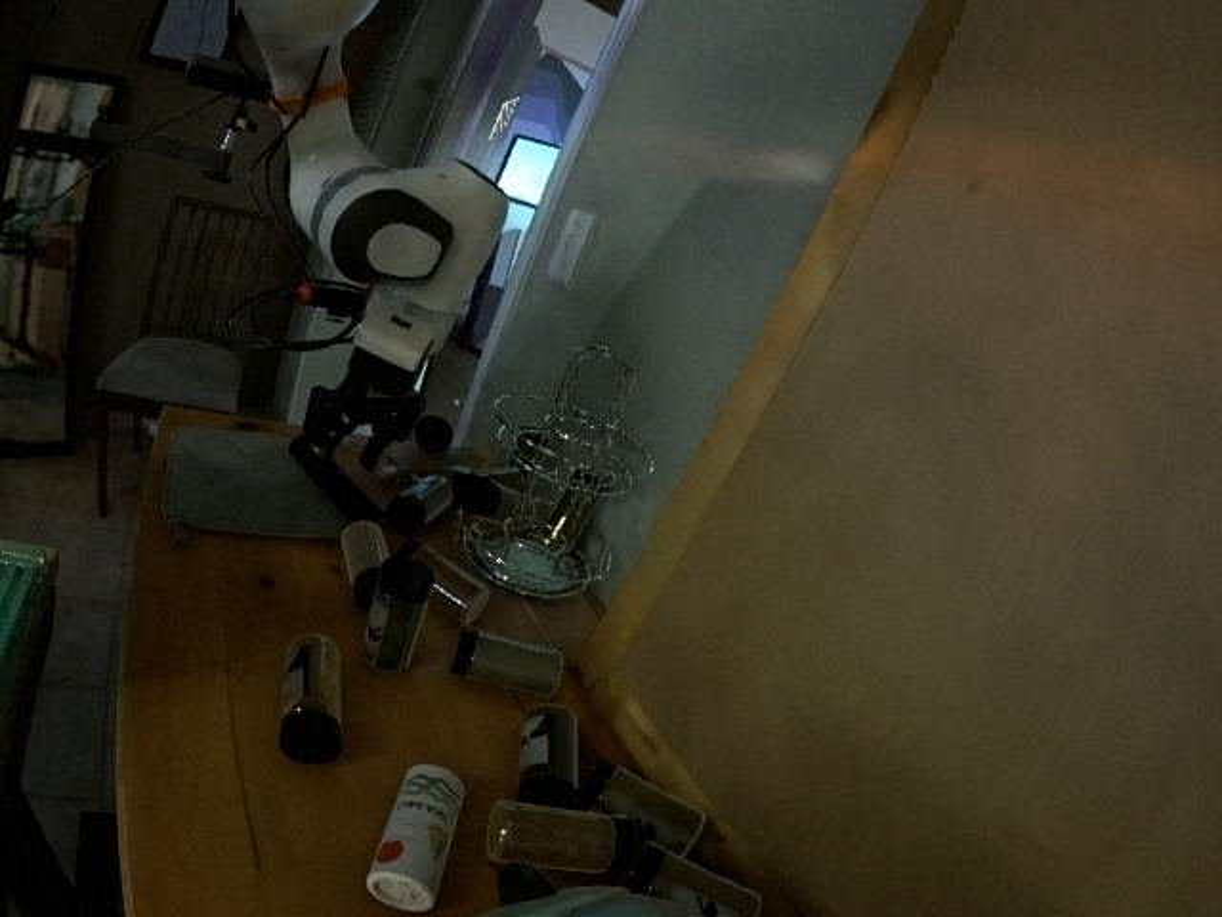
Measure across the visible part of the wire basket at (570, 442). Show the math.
Physical span: about 27.5 cm
Edge pixels: (518, 595), (604, 347)
Apparent span = sqrt((604 - 518)^2 + (595 - 347)^2) = 262 px
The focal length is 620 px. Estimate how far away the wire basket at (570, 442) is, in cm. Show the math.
Depth = focal length * physical span / apparent span = 620 * 27.5 / 262 = 65.1 cm
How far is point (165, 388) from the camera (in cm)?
146.3
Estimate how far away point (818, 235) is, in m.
0.45
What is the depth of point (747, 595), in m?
0.43
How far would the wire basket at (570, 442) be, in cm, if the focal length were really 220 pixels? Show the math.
Depth = focal length * physical span / apparent span = 220 * 27.5 / 262 = 23.1 cm
